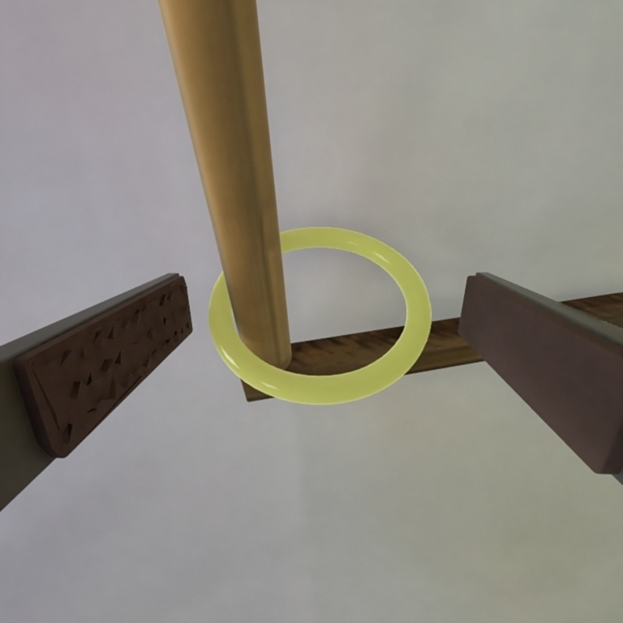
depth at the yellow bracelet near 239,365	3.2 inches
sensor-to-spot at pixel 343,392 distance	3.0 inches
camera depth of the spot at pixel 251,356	3.3 inches
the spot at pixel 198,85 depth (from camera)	2.2 inches
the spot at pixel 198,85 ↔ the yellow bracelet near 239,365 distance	2.5 inches
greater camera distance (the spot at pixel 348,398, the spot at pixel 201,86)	the spot at pixel 348,398
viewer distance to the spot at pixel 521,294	2.8 inches
